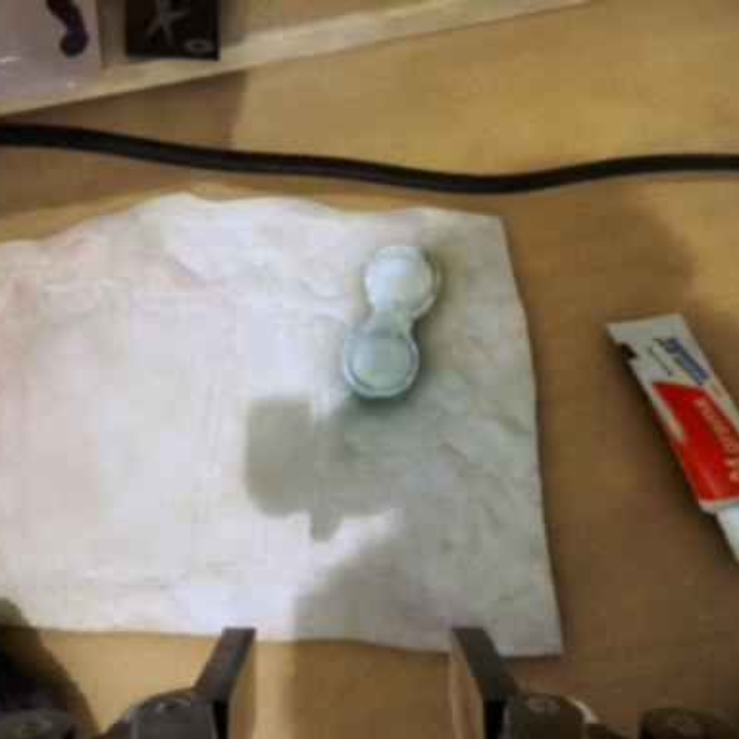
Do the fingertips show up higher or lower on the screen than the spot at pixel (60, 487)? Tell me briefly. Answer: The fingertips are lower in the image.
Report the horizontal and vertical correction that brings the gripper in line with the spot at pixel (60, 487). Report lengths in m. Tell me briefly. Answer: Needs 0.114 m left and 0.029 m up to point at the spot at pixel (60, 487).
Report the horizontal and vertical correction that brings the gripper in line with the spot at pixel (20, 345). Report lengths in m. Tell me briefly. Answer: Needs 0.140 m left and 0.087 m up to point at the spot at pixel (20, 345).
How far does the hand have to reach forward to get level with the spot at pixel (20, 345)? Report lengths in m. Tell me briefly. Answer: The spot at pixel (20, 345) is 0.114 m ahead.
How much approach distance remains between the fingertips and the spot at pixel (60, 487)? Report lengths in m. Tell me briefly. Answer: 0.099 m ahead.
